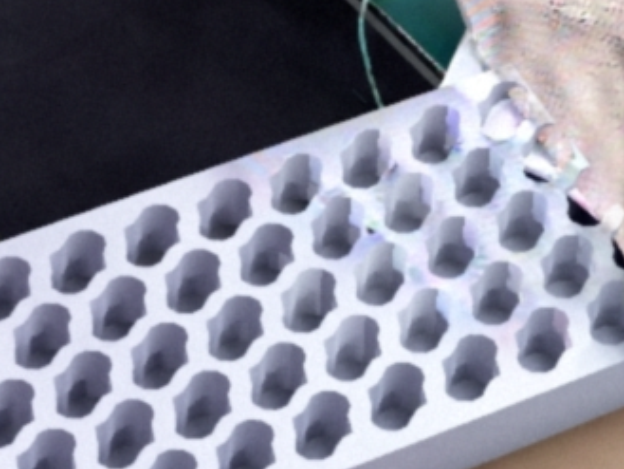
<question>Are the camera and the white tray at column 93, row 454 separated by more than 10 feet? True or false?</question>
<answer>false</answer>
<question>What's the distance from my viewpoint to the spot at column 277, row 141 in feet? Roughly is fine.</question>
<answer>12</answer>
<question>How far from the camera would you say the spot at column 353, row 19 is in feet? Roughly is fine.</question>
<answer>13</answer>
<question>So how far away from us is the spot at column 152, row 245 in this picture in feet? Roughly is fine.</question>
<answer>8</answer>
<question>Range to the spot at column 272, row 278 in feet? Roughly is fine.</question>
<answer>8</answer>
